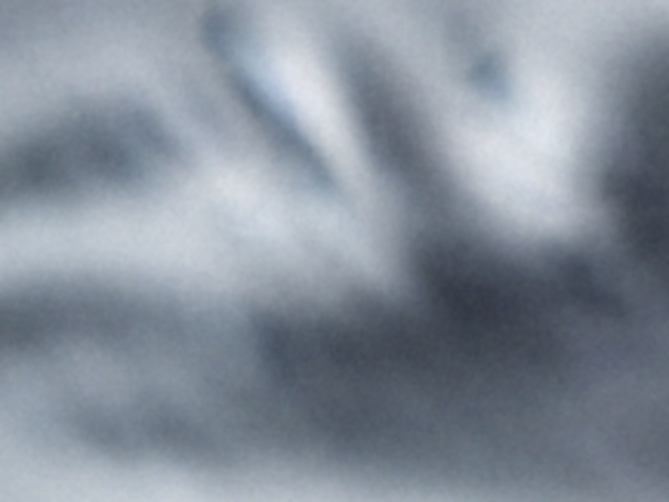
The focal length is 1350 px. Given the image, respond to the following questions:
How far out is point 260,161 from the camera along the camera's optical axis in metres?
0.173

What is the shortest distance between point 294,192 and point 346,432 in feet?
0.105

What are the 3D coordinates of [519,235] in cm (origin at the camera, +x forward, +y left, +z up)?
(17.2, -2.3, 0.2)

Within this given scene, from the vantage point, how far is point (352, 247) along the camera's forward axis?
174 millimetres

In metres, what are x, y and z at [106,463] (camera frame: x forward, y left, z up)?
(0.174, 0.030, -0.028)

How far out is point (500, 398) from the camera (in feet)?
0.575

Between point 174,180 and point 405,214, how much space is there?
3.0cm

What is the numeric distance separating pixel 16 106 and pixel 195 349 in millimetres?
39

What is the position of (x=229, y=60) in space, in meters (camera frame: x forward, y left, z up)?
(0.171, 0.013, 0.024)

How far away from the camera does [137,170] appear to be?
0.569 ft

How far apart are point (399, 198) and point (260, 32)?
27 millimetres

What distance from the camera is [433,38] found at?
169mm

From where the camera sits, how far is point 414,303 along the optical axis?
6.85 inches

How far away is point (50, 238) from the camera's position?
0.173m

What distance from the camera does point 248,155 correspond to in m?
0.173

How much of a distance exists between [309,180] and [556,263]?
0.033m

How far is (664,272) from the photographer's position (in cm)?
17.1
